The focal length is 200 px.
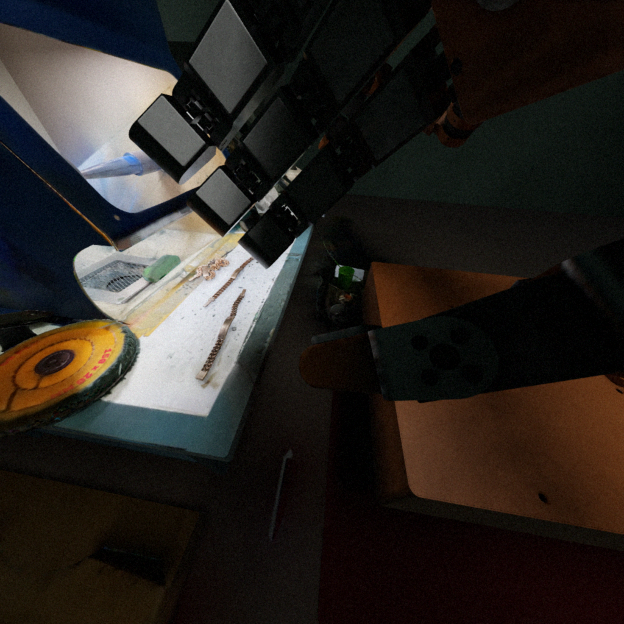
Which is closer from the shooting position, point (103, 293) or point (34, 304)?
point (34, 304)

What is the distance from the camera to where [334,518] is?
0.45 metres

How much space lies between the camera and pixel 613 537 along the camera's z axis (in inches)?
9.76

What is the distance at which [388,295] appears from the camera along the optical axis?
1.735 ft

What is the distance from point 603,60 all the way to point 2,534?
2.855 feet

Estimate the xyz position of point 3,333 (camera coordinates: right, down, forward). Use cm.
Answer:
(-40.7, 2.9, 26.4)

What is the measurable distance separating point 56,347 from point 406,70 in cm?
42.9

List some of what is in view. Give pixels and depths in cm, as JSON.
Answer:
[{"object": "large wheel", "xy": [67, 368], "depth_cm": 23.4}, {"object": "chain bracelet", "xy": [204, 373], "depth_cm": 25.1}, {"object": "mesh grate", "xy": [105, 264], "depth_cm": 49.7}, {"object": "green block", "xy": [166, 267], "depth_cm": 46.9}]

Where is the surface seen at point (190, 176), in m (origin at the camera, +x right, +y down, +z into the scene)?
(-0.081, -0.090, 0.133)

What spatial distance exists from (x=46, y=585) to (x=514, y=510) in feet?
2.38

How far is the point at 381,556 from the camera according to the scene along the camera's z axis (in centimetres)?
40.9

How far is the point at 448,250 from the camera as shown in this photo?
4.975ft

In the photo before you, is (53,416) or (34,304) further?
(34,304)

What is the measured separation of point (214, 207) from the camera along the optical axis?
132 mm

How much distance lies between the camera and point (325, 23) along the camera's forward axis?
95 mm

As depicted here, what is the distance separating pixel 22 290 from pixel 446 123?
2.520 ft

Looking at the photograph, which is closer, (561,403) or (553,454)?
(553,454)

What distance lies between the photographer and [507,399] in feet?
1.10
